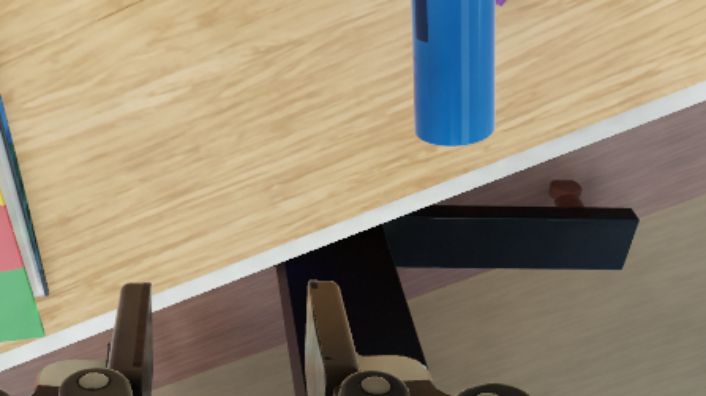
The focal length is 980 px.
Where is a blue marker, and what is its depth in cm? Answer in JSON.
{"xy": [443, 3], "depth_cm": 20.7}
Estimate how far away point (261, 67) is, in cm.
41.4
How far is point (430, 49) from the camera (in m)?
0.21
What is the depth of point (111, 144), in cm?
43.3
